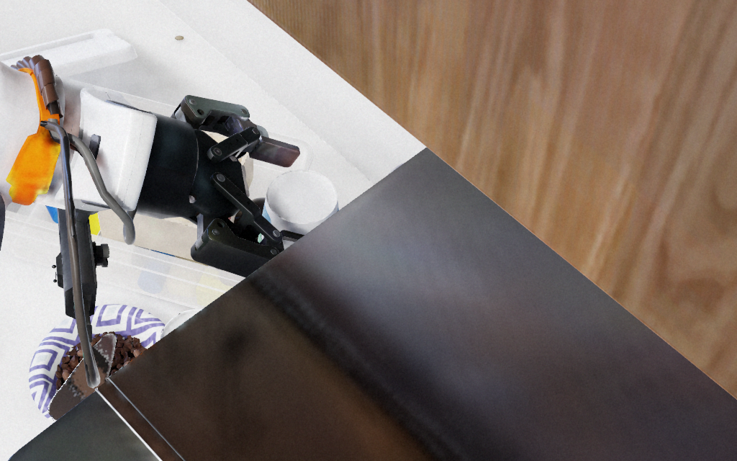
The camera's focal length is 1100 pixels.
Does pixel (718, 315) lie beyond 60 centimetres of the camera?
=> No.
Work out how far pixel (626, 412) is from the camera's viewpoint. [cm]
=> 66.1 centimetres.
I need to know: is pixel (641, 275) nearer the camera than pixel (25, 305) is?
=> Yes.
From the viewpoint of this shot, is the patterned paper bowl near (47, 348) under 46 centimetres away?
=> No.
